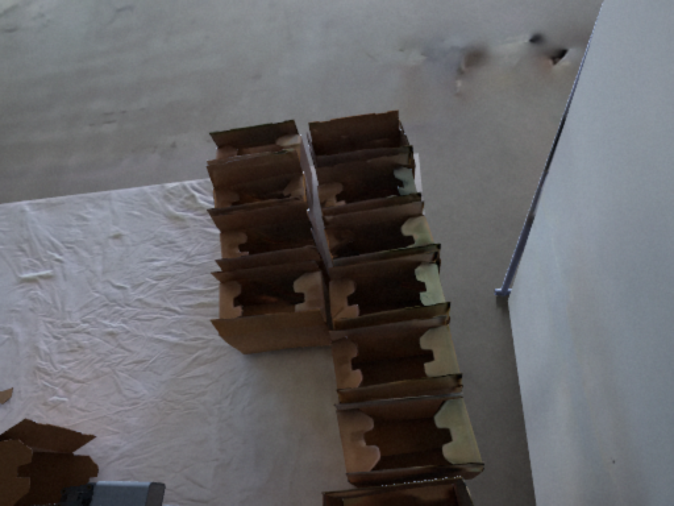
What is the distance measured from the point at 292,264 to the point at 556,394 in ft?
2.238

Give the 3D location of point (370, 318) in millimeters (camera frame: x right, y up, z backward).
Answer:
(54, -104, -737)

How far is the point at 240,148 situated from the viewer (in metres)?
1.037

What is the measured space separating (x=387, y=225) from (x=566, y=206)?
0.348 meters

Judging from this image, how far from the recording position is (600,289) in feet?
2.385

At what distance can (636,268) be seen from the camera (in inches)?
23.55

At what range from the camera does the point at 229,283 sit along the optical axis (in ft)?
2.772

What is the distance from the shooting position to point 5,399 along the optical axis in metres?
0.949

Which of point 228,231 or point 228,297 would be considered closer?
point 228,297

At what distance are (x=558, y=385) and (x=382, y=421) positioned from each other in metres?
0.449

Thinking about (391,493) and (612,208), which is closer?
(612,208)

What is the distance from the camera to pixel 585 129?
767mm

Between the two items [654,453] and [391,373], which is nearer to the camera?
[654,453]

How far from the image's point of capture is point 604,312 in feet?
2.345

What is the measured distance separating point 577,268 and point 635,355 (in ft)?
0.836

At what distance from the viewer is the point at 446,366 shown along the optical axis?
0.716 meters

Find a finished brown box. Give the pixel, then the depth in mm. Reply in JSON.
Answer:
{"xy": [274, 297], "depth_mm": 940}

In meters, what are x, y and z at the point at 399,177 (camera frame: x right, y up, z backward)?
(0.119, 0.145, -0.879)
